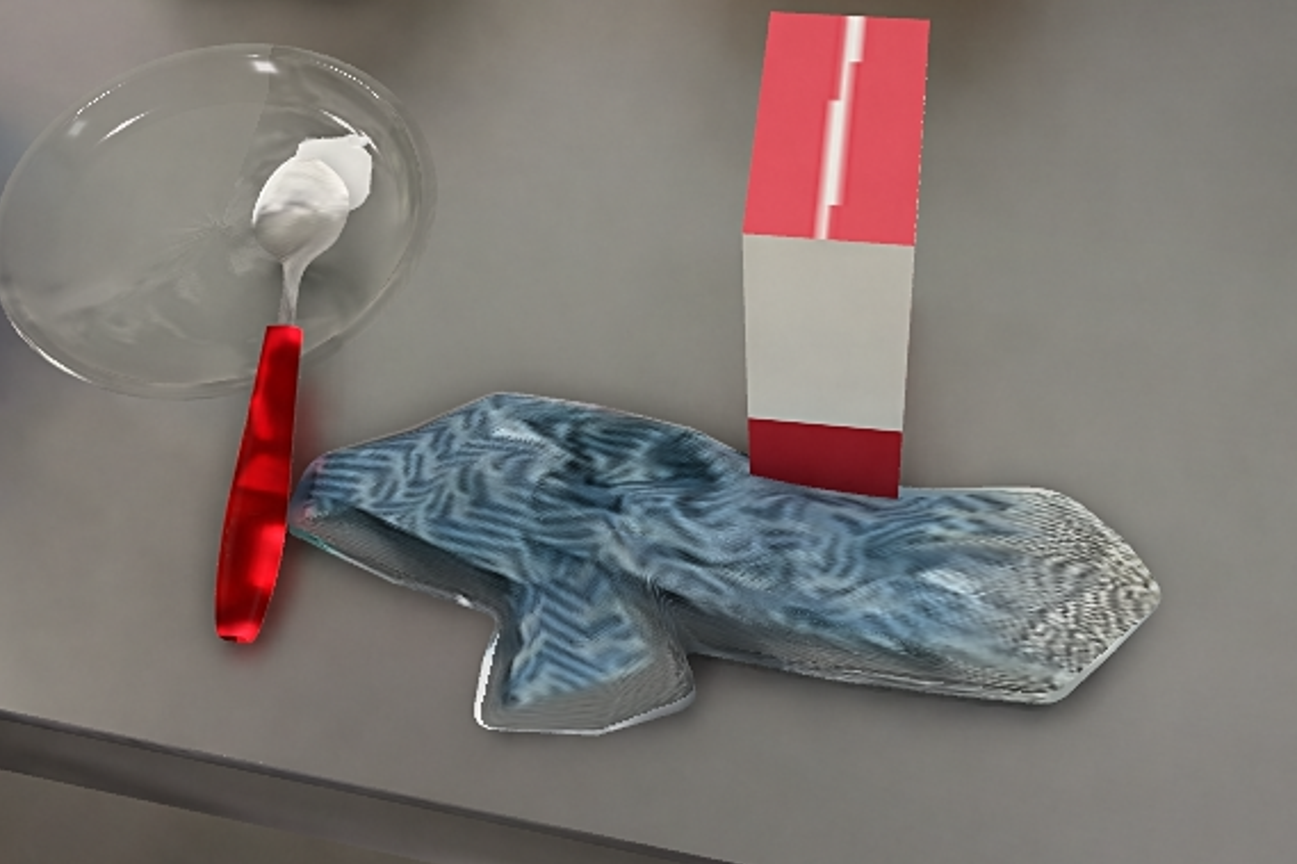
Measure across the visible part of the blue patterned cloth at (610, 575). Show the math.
Actual size ≈ 23.0 cm
Opposite edges: (289, 530), (1116, 648)
Apparent size = √((1116 - 289)² + (648 - 530)²) = 835 px
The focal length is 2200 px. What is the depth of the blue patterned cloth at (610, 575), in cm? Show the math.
Depth = focal length × actual size / apparent size = 2200 × 23.0 / 835 = 60.6 cm
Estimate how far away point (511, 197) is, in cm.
71.9
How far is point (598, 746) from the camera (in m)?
0.593
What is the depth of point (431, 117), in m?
0.746
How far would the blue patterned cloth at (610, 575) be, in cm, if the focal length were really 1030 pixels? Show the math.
Depth = focal length × actual size / apparent size = 1030 × 23.0 / 835 = 28.4 cm
